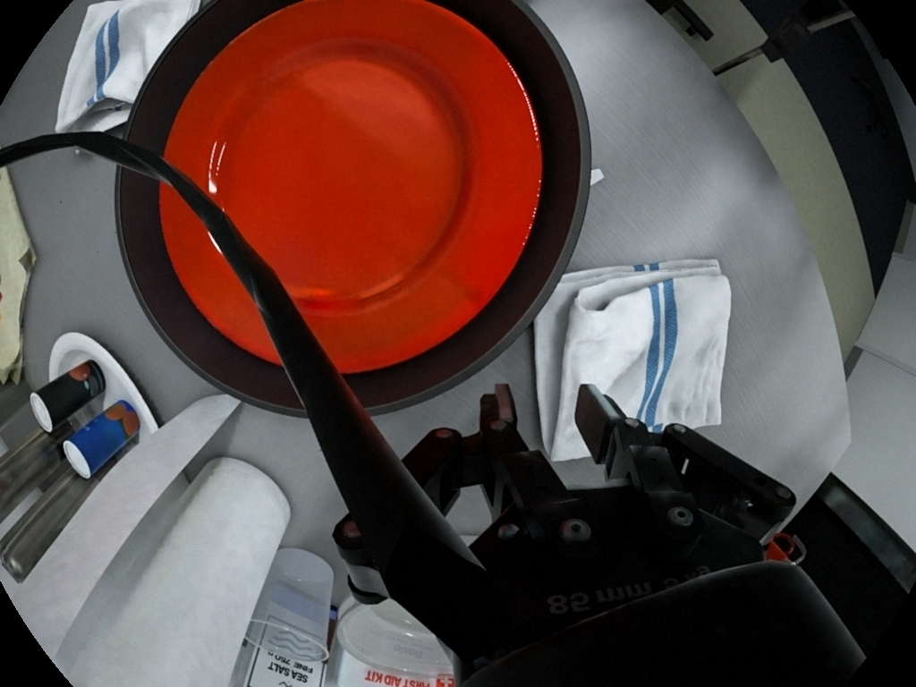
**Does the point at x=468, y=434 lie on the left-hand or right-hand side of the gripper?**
That's left.

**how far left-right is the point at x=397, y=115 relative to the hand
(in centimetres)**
7.9 centimetres left, roughly.

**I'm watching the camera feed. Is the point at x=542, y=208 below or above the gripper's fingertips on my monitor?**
In the photo, the point at x=542, y=208 is above the gripper's fingertips.

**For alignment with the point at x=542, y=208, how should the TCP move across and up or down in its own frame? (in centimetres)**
In the tool frame, pointing the fingers straight at the point at x=542, y=208 calls for a shift of 1.0 centimetres right and 9.4 centimetres up.

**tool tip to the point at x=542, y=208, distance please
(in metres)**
It's 0.118 metres.

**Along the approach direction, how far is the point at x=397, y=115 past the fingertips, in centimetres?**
Roughly 6.7 centimetres.

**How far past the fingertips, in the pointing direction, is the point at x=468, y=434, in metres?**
0.099 metres in the pointing direction.

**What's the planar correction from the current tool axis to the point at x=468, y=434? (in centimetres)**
The gripper should go 3.5 centimetres left and 8.0 centimetres down.

